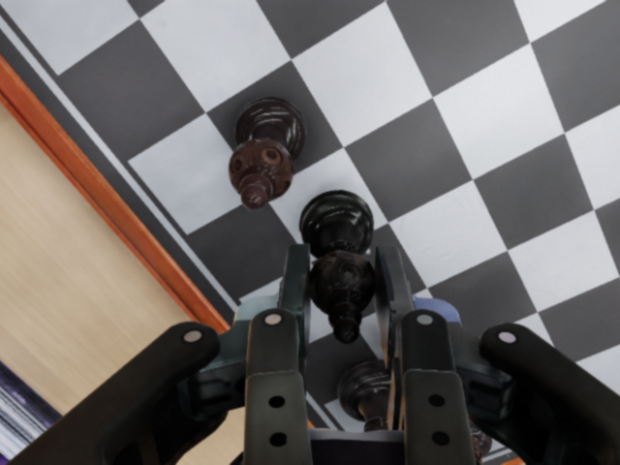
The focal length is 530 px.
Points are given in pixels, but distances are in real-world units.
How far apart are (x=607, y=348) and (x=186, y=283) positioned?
207mm

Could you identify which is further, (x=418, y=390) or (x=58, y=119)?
(x=58, y=119)

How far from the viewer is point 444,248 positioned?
0.235 metres

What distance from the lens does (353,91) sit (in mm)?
203

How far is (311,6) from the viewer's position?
0.189 meters

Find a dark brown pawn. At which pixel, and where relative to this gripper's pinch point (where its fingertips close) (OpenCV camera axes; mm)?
(271, 167), offset (-22, -33, -12)

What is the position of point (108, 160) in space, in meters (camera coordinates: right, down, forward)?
(-0.082, -0.029, 0.219)

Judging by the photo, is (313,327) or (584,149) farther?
(313,327)

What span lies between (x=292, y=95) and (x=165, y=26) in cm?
5.1

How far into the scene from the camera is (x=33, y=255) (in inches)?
10.42

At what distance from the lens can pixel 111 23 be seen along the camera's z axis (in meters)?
0.194

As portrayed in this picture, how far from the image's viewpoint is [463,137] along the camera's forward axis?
211 millimetres

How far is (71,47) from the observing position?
0.651 ft

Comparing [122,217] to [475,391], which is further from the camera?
[122,217]

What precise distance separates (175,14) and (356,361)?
176mm

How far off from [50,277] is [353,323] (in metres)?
0.188

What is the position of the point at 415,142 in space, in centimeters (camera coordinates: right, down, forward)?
(4.2, -3.6, 21.2)

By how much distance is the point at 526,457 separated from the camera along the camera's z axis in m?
0.122
